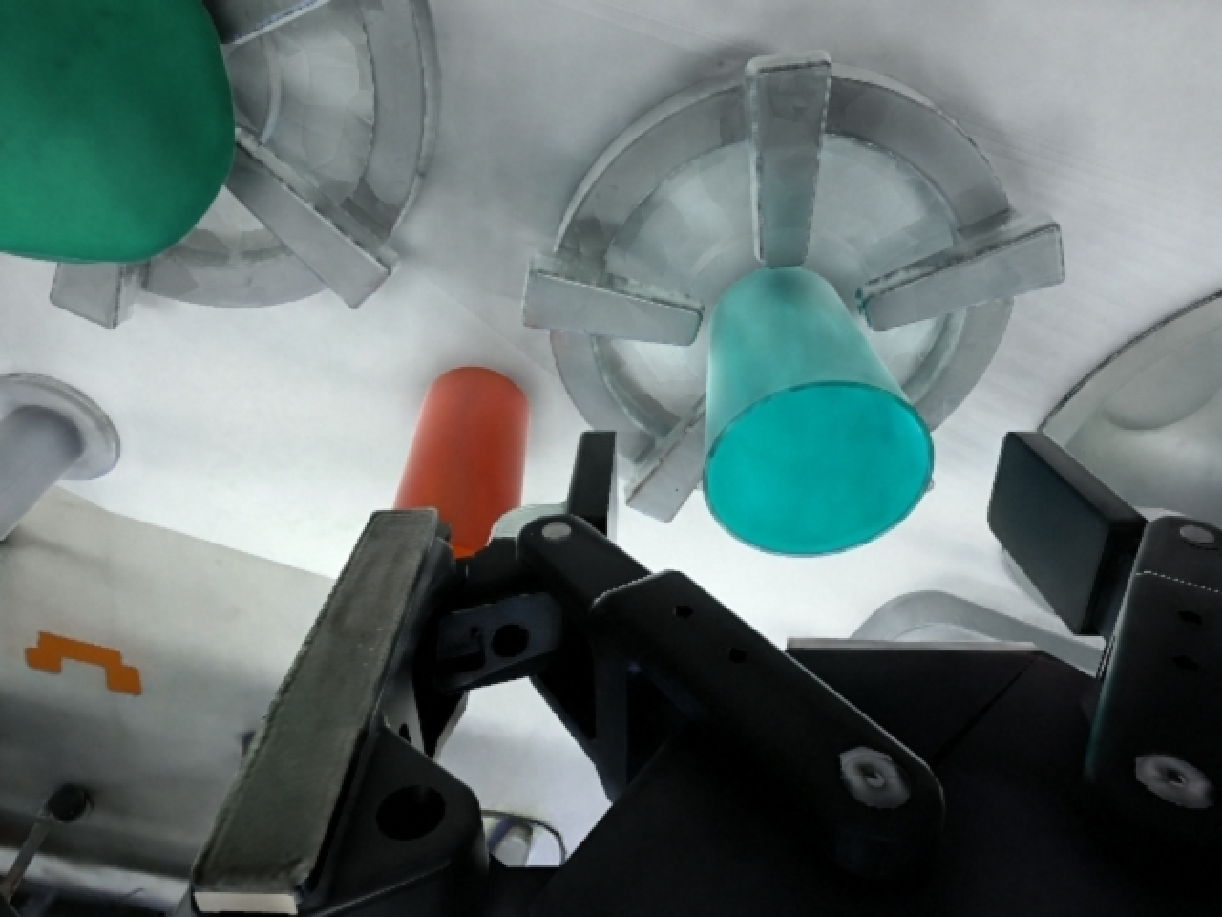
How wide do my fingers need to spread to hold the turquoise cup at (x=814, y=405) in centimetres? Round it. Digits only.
4
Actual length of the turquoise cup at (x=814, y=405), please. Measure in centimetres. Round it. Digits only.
7
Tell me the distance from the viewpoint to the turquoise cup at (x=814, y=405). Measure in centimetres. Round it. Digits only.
21
